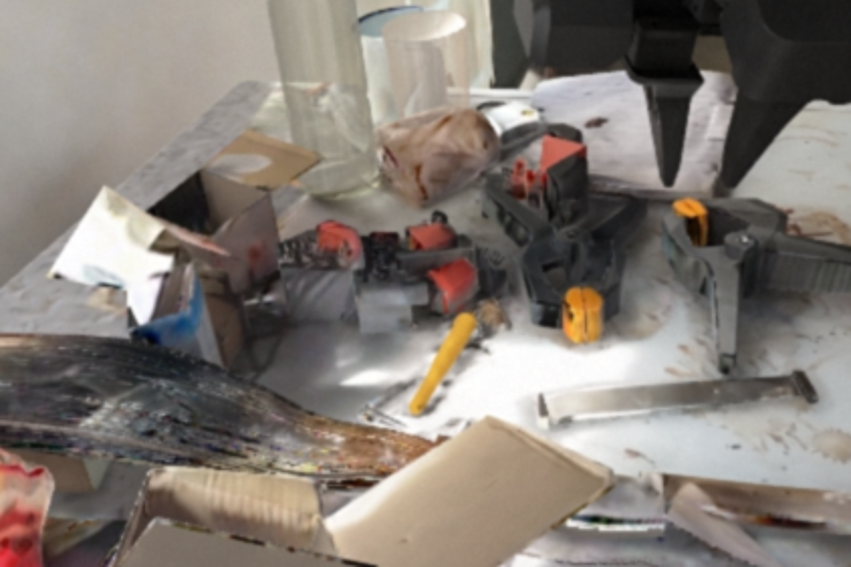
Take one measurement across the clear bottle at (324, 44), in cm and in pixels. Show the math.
Physical size: about 6.3 cm
Edge pixels: (276, 53), (360, 38)
Apparent size = sqrt((360 - 276)^2 + (53 - 38)^2) = 85 px
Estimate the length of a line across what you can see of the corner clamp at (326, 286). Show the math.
Physical size: about 6.2 cm
Edge pixels: (315, 230), (333, 320)
Apparent size = sqrt((333 - 315)^2 + (320 - 230)^2) = 92 px
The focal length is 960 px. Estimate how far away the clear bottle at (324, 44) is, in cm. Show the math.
Distance from the camera = focal length * physical size / apparent size = 960 * 6.3 / 85 = 71.2 cm
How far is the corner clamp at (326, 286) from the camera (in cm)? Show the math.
Distance from the camera = focal length * physical size / apparent size = 960 * 6.2 / 92 = 64.7 cm
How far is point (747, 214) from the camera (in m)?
0.611
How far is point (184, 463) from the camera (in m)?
0.444
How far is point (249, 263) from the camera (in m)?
0.655
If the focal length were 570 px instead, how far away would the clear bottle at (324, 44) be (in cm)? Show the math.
Distance from the camera = focal length * physical size / apparent size = 570 * 6.3 / 85 = 42.2 cm
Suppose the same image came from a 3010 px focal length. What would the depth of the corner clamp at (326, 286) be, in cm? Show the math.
Distance from the camera = focal length * physical size / apparent size = 3010 * 6.2 / 92 = 202.8 cm
